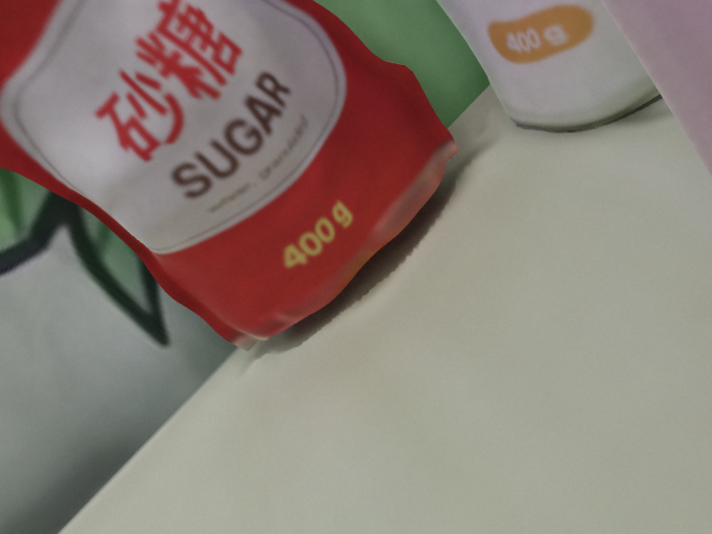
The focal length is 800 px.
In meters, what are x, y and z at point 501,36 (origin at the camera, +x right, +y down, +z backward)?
(0.044, -0.069, -0.241)

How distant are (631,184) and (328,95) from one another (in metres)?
0.089

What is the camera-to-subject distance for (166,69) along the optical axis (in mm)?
216

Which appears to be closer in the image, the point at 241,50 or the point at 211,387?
the point at 241,50

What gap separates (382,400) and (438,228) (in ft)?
0.217

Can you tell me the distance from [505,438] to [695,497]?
0.048 m

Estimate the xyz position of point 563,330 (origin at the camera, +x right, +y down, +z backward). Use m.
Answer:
(0.050, 0.015, -0.195)

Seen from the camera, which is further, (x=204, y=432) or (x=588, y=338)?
(x=204, y=432)

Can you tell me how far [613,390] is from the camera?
17.3cm

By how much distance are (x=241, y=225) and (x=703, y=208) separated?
0.427 ft

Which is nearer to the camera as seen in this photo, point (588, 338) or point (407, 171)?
point (588, 338)

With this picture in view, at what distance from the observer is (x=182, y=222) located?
9.46 inches

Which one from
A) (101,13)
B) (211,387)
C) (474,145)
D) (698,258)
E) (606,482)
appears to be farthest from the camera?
(211,387)

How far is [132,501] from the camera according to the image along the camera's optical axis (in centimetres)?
29.4

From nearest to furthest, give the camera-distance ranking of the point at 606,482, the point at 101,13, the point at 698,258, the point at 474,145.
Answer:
the point at 606,482 → the point at 698,258 → the point at 101,13 → the point at 474,145

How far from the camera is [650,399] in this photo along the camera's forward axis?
0.543ft

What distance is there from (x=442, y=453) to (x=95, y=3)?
0.148 meters

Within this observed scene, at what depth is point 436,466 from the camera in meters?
0.196

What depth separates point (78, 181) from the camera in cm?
24.1

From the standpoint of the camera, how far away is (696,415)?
0.156 metres

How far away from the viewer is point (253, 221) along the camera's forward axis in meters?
0.246

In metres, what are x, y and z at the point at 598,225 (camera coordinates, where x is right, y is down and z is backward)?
(0.063, -0.011, -0.210)
